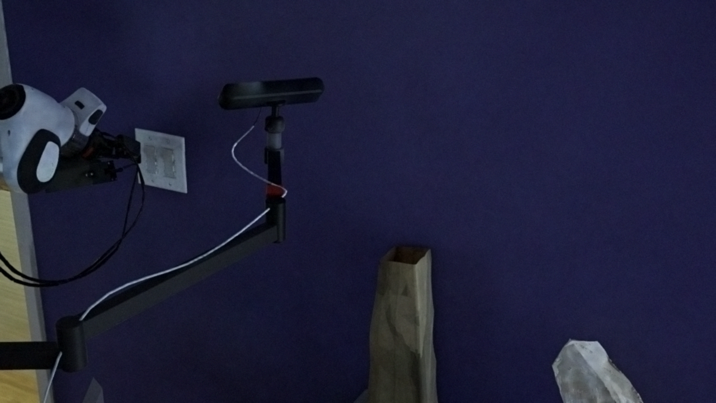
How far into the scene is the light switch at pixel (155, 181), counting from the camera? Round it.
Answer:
roughly 1.8 meters
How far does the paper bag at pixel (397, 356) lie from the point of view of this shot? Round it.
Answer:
roughly 1.5 meters
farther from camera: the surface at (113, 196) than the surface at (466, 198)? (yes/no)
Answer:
yes
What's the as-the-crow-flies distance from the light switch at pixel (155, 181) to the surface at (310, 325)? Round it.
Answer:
roughly 0.5 meters
